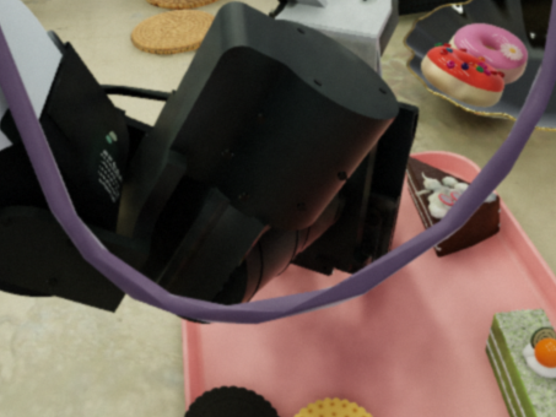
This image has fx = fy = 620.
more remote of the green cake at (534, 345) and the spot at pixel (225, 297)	The green cake at (534, 345).
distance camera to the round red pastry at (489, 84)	483 mm.
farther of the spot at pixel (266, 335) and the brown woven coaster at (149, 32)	The brown woven coaster at (149, 32).
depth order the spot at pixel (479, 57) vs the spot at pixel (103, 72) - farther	The spot at pixel (103, 72).
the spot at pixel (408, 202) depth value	446 mm.
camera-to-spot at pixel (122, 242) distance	215 mm.
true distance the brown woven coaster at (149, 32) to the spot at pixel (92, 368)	433 mm.
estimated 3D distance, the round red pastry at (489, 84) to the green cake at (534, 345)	247 mm.
